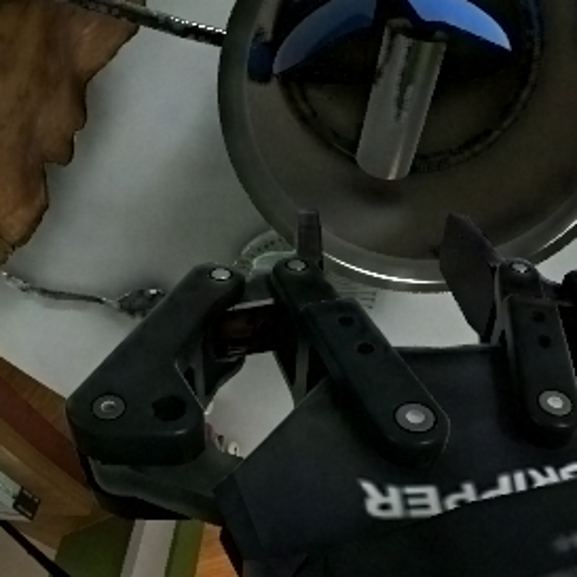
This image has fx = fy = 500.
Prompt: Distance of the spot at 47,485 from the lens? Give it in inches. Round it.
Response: About 24 in

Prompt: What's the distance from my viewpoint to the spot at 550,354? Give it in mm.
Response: About 87 mm

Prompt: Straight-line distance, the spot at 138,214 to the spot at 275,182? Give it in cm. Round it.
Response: About 16 cm

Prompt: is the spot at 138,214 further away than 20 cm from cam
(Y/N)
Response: Y

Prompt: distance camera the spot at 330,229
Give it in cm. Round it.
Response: About 22 cm

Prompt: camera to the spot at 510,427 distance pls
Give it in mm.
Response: About 81 mm

